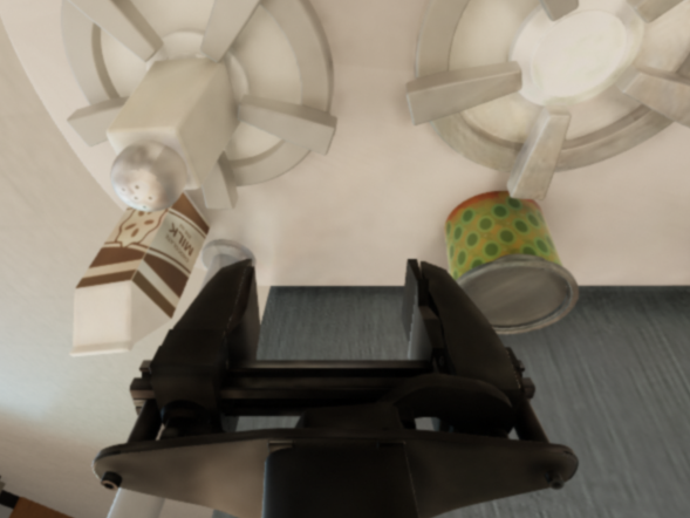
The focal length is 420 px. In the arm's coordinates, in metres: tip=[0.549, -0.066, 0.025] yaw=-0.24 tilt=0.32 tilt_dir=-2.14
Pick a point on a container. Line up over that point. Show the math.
Container: at (162, 162)
Going straight down, the gripper lands at: (351, 121)
Error right in the image ~ -0.063 m
Error up in the image ~ 0.028 m, ignoring height (the point only appears below the landing spot because of the viewpoint)
Image right, in the arm's axes = (cos(yaw), sin(yaw)) = (cos(-0.24), sin(-0.24)) = (0.971, -0.238)
Image up, in the arm's axes = (-sin(yaw), cos(yaw)) = (0.238, 0.971)
Move = error right * image right + error up * image up = -0.063 * (0.971, -0.238) + 0.028 * (0.238, 0.971) = (-0.055, 0.042) m
Goal = tip + move = (0.549, -0.066) + (-0.055, 0.042) = (0.494, -0.024) m
Distance to move = sqrt((-0.055)**2 + 0.042**2) = 0.069 m
Already lined up (within 0.02 m)? 0.069 >= 0.02, so no
